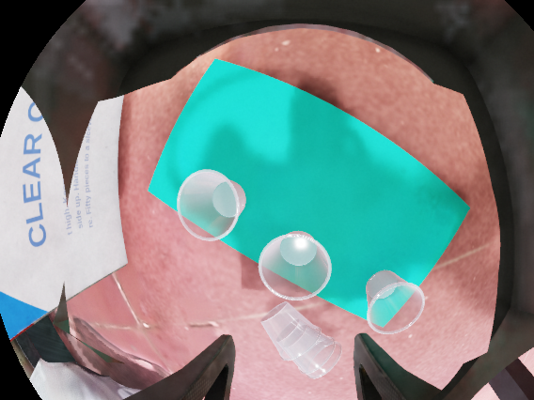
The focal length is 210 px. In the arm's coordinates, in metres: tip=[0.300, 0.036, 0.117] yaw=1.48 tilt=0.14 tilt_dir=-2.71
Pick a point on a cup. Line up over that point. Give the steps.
Cup: at (284, 259)
Spot straight below the gripper: (300, 281)
Error right in the picture ≈ -0.012 m
Error up in the picture ≈ 0.019 m
Picture right, in the arm's axes = (cos(yaw), sin(yaw)) = (cos(1.48), sin(1.48)) = (0.091, 0.996)
Picture up, in the arm's axes = (-sin(yaw), cos(yaw)) = (-0.996, 0.091)
Move = error right * picture right + error up * picture up = -0.012 * (0.091, 0.996) + 0.019 * (-0.996, 0.091) = (-0.020, -0.010) m
Target = tip + move = (0.300, 0.036) + (-0.020, -0.010) = (0.280, 0.026) m
Length of the move = sqrt((-0.020)^2 + (-0.010)^2) = 0.022 m
Already lined up (within 0.02 m)? 0.022 >= 0.02, so no
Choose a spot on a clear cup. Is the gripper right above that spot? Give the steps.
Clear cup: at (395, 311)
Spot straight below the gripper: (300, 281)
Error right in the picture ≈ 0.073 m
Error up in the picture ≈ -0.017 m
Picture right, in the arm's axes = (cos(yaw), sin(yaw)) = (cos(1.48), sin(1.48)) = (0.091, 0.996)
Picture up, in the arm's axes = (-sin(yaw), cos(yaw)) = (-0.996, 0.091)
Move = error right * picture right + error up * picture up = 0.073 * (0.091, 0.996) + (-0.017) * (-0.996, 0.091) = (0.024, 0.071) m
Target = tip + move = (0.300, 0.036) + (0.024, 0.071) = (0.324, 0.107) m
Length of the move = sqrt(0.024^2 + 0.071^2) = 0.075 m
Lined up (within 0.02 m)? 0.075 >= 0.02, so no
